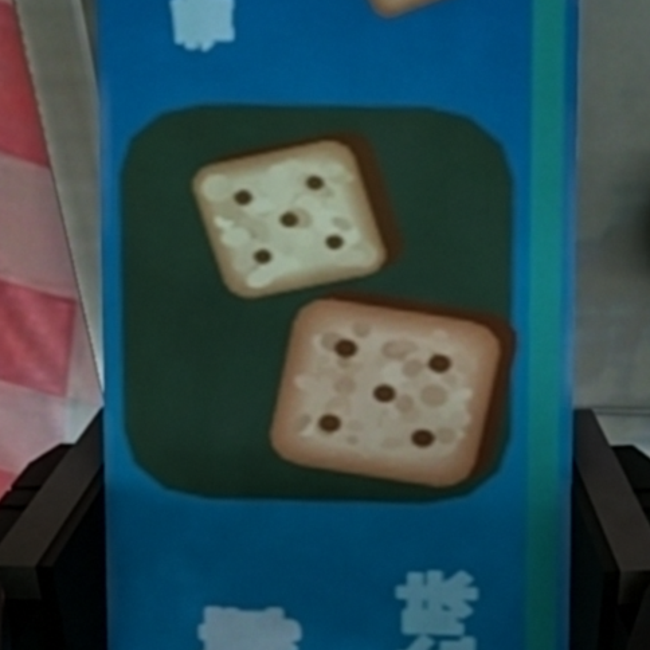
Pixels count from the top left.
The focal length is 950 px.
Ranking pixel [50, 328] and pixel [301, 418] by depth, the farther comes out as pixel [50, 328].
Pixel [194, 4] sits 104 mm from the camera.
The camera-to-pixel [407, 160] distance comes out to 102 mm.
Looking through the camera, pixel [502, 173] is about 101 mm away.
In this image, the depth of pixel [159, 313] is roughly 106 mm.
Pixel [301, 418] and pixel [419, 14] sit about 45 mm from each other.
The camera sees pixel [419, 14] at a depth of 101 mm.
